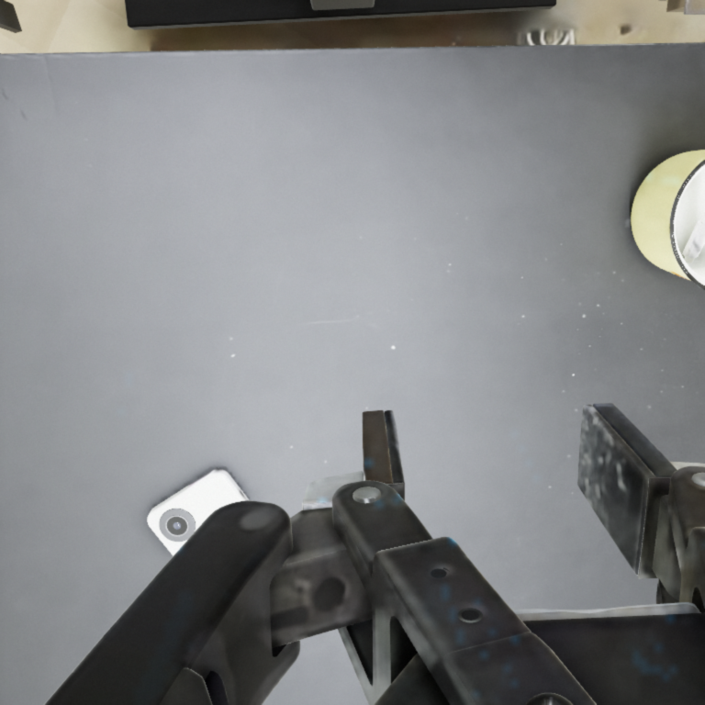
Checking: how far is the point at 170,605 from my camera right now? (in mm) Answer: 98 millimetres
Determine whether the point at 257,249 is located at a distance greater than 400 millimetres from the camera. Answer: yes
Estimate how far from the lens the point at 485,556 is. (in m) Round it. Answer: 0.60 metres
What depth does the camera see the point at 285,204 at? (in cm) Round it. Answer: 53 centimetres
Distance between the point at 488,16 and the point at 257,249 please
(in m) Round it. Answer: 0.84 metres
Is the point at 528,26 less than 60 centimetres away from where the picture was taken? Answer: no
